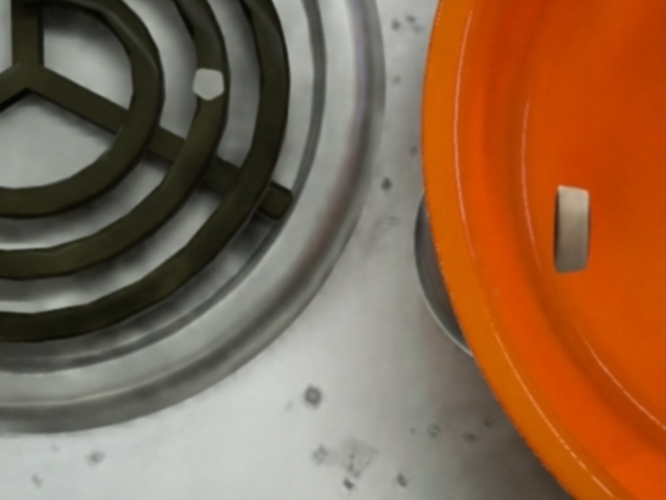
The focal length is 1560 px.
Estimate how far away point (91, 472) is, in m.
0.300
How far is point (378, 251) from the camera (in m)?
0.298
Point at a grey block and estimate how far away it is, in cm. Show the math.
Location: (579, 212)
Opposite edges: (572, 187), (572, 272)
Apparent size = 272 - 187 = 85 px
True size: about 1.5 cm
Depth = focal length * true size / apparent size = 1560 * 1.5 / 85 = 27.5 cm
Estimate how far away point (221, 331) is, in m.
0.288
